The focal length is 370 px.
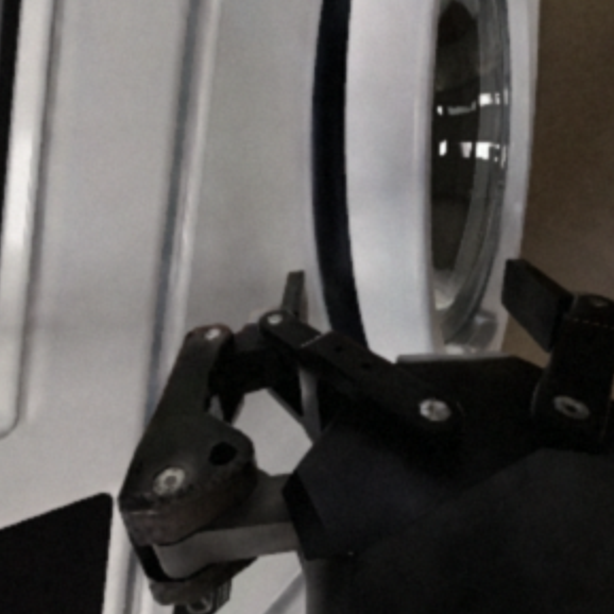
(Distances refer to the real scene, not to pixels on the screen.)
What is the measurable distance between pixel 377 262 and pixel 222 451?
135mm

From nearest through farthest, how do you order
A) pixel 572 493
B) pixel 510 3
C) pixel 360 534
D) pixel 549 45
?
1. pixel 572 493
2. pixel 360 534
3. pixel 510 3
4. pixel 549 45

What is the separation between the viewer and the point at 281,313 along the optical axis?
0.387 feet

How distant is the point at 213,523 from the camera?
0.239ft

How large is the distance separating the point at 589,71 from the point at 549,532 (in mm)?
1038

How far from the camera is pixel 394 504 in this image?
0.065m

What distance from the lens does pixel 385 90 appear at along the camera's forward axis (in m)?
0.154

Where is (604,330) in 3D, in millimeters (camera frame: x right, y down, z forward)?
(74, 4, 89)

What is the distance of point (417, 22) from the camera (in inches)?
5.55

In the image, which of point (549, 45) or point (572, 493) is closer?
point (572, 493)

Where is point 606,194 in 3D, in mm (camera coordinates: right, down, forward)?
(635, -249, 711)

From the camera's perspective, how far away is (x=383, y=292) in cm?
19.7

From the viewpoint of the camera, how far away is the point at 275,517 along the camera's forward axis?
0.072 metres

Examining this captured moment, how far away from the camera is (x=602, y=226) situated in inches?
28.49

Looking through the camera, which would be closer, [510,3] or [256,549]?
[256,549]

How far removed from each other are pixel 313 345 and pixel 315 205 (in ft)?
0.404

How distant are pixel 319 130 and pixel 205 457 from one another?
0.535 feet
